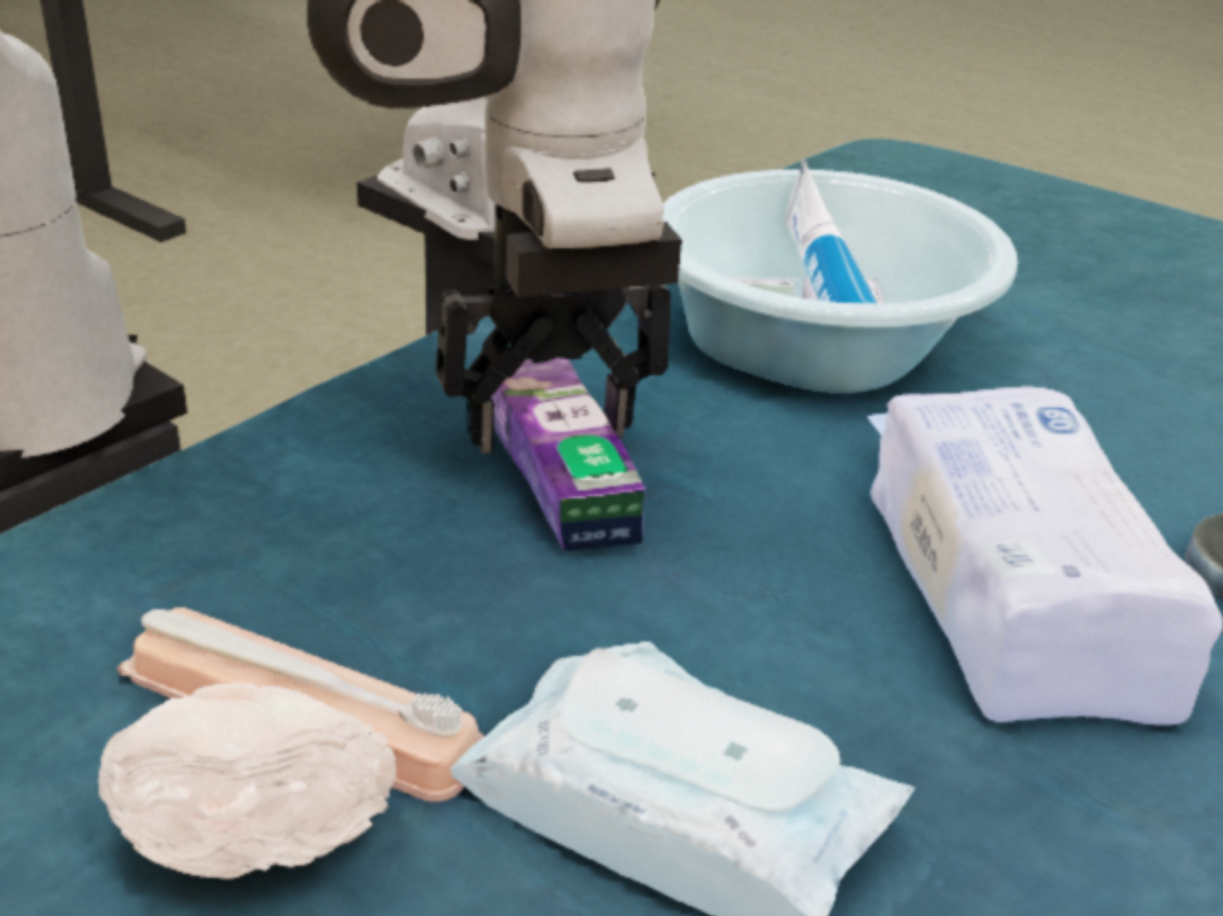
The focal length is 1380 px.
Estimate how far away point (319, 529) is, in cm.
84.5
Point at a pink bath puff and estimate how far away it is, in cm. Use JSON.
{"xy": [285, 806], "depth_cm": 56.7}
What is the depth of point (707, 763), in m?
0.612
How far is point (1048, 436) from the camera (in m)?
0.794
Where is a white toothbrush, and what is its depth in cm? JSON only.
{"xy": [445, 719], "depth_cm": 66.2}
